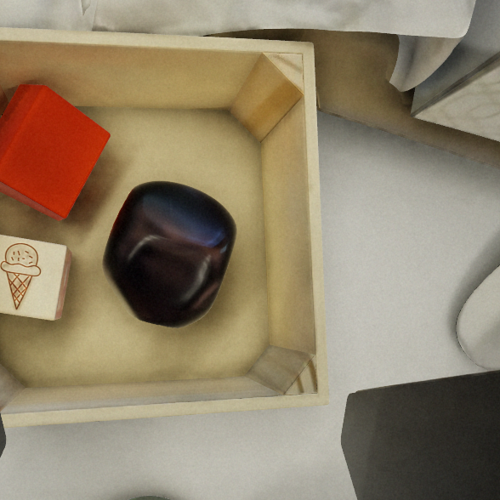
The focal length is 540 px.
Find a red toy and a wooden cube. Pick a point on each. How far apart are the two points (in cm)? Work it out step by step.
Red toy: at (34, 157), depth: about 20.0 cm
Wooden cube: at (18, 279), depth: about 20.2 cm
Gap across the image: about 4.6 cm
Depth gap = 20.2 - 20.0 = 0.2 cm
Total distance = sqrt(gap across the image^2 + depth gap^2) = sqrt(4.6^2 + 0.2^2) = 4.6 cm
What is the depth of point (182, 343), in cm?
24.1
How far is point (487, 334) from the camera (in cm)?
26.8
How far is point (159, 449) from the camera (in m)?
0.242
